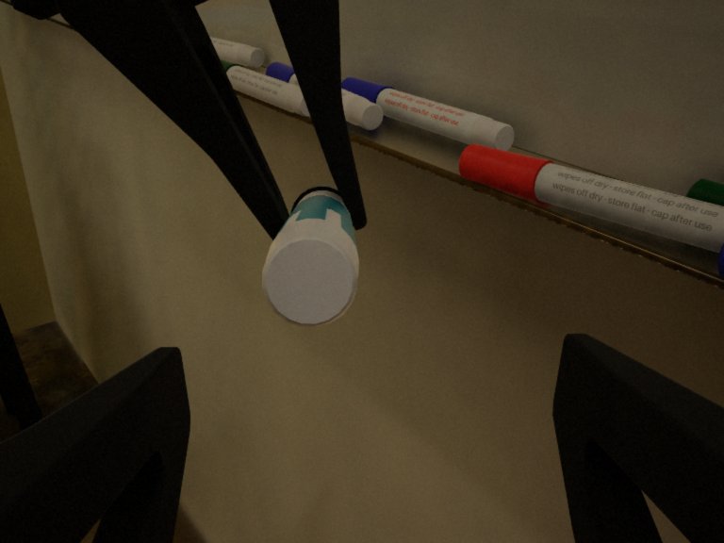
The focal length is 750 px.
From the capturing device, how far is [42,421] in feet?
0.242

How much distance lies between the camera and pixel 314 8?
16.2 cm

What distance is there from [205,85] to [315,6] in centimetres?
2.9

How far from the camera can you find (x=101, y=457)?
2.91 inches

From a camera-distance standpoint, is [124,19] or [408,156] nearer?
[124,19]

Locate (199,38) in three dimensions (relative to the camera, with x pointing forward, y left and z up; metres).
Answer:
(0.190, 0.041, 0.059)

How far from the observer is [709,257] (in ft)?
0.854

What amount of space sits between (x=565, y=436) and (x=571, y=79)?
0.274 metres

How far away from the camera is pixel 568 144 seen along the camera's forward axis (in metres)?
0.353

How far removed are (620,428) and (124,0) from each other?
12.8 centimetres

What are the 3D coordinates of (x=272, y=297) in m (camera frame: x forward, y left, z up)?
(0.111, 0.013, -0.004)

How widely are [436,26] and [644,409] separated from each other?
1.195 ft

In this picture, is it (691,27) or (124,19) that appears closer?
(124,19)

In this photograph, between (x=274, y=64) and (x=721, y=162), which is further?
(x=274, y=64)

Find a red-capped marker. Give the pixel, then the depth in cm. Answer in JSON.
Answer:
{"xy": [567, 182], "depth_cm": 29.1}

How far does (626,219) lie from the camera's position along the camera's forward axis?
0.906ft

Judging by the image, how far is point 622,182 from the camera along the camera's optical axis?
28.1 cm

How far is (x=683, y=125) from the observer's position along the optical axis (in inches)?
11.88
